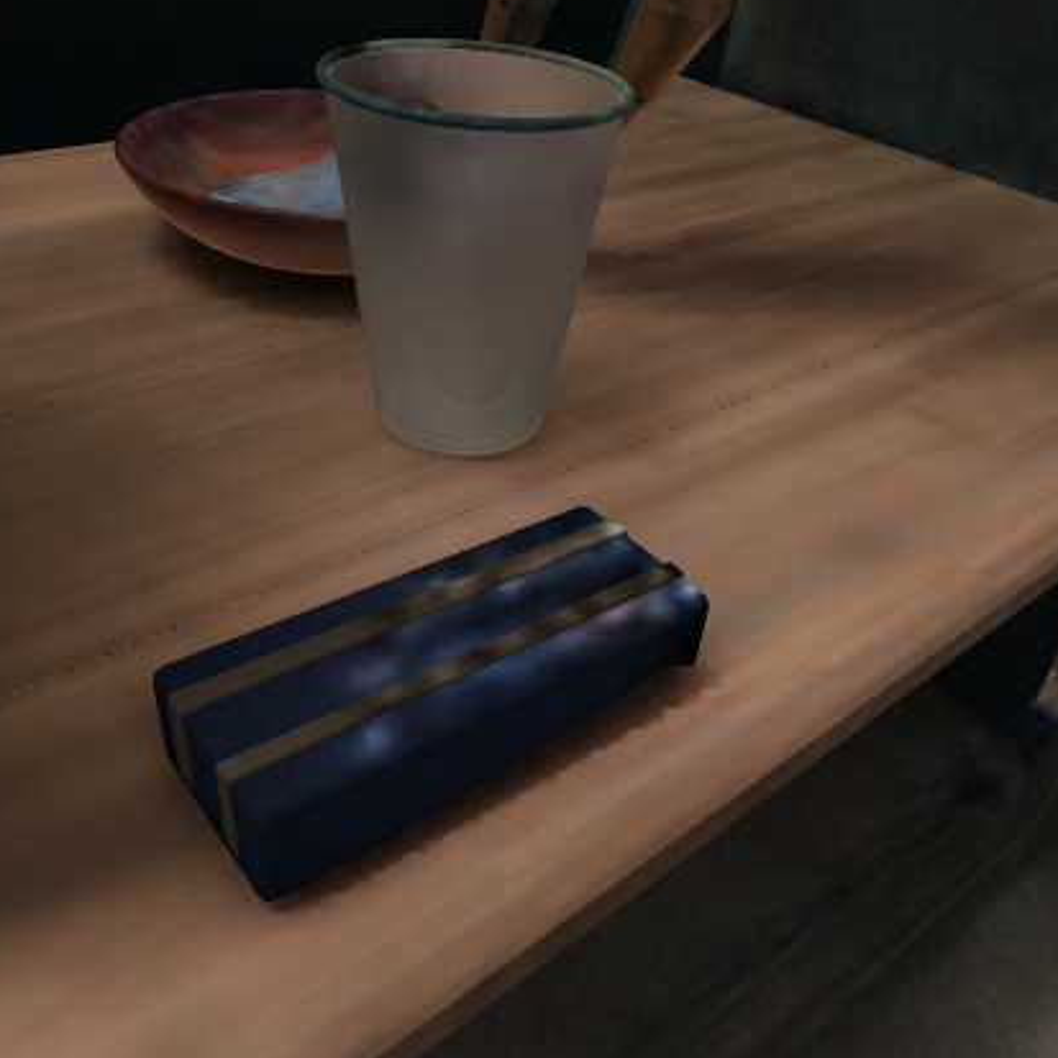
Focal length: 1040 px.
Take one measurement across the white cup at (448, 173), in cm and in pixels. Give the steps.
True size ~ 14.3 cm
Edges: (380, 417), (486, 41)
Size in the image = sqrt((486 - 380)**2 + (417 - 41)**2) = 391 px
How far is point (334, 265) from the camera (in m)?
0.476
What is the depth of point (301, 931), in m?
0.234
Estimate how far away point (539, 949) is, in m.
0.240
